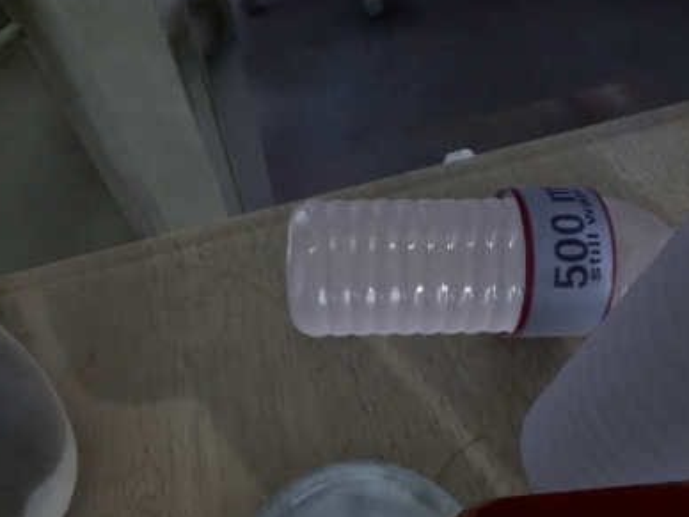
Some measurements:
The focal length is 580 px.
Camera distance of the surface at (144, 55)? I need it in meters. 0.471 m
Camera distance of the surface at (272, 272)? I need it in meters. 0.288 m
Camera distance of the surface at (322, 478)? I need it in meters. 0.183 m
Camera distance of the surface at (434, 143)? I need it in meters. 1.528 m
